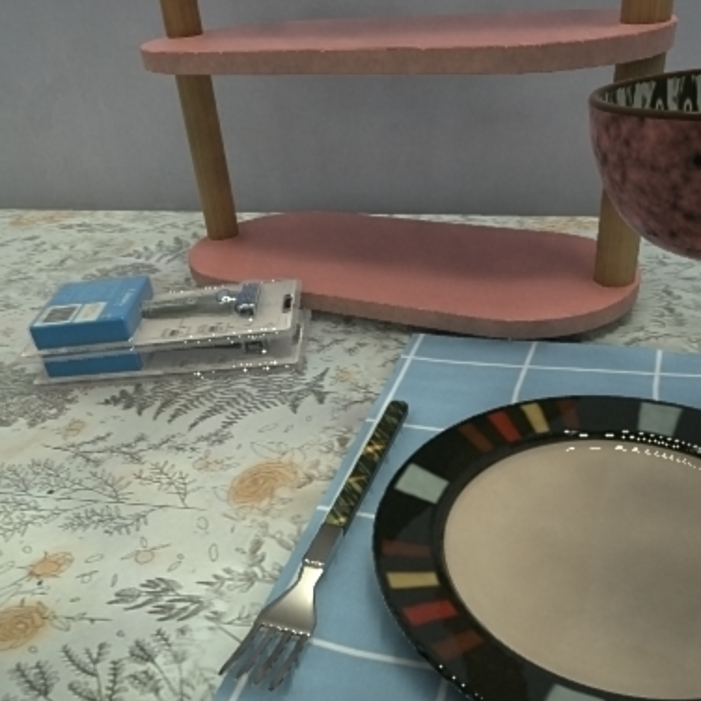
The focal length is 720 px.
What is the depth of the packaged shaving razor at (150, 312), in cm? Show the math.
True size ≈ 19.1 cm
Edges: (28, 325), (300, 297)
Size in the image = √((300 - 28)² + (325 - 297)²) = 273 px
Depth = focal length · true size / size in the image = 720 · 19.1 / 273 = 50.4 cm
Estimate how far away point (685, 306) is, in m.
0.547
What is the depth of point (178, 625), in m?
0.325
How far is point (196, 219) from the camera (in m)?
0.820
